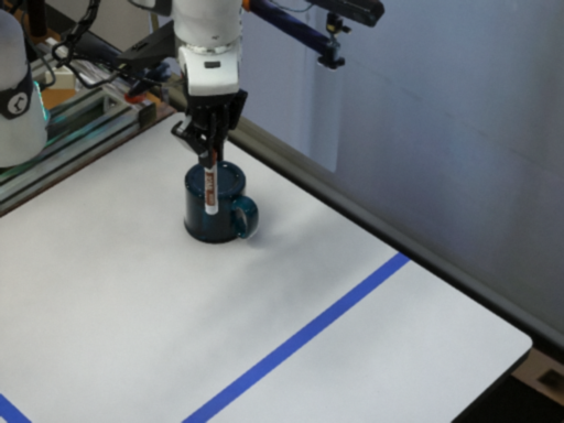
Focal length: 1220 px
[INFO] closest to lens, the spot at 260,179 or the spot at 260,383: the spot at 260,383
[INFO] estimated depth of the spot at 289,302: 1.8 m
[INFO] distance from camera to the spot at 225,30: 1.5 m
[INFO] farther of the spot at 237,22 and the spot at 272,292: the spot at 272,292
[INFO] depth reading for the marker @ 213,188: 1.8 m
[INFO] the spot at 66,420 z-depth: 1.7 m
